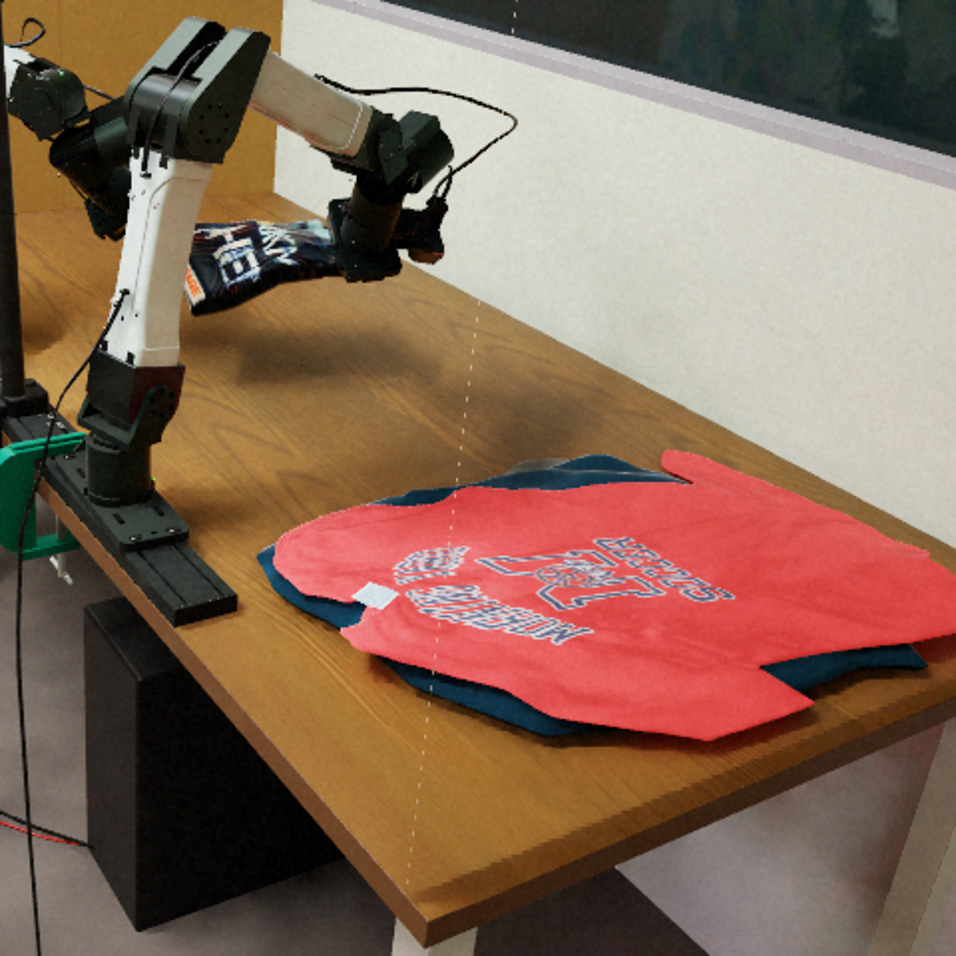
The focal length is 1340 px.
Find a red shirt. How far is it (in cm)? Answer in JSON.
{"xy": [721, 602], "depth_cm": 121.7}
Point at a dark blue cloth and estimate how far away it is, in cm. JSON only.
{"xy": [538, 723], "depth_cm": 105.8}
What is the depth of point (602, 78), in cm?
172.5
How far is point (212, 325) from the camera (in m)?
1.847
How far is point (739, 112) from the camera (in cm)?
154.8
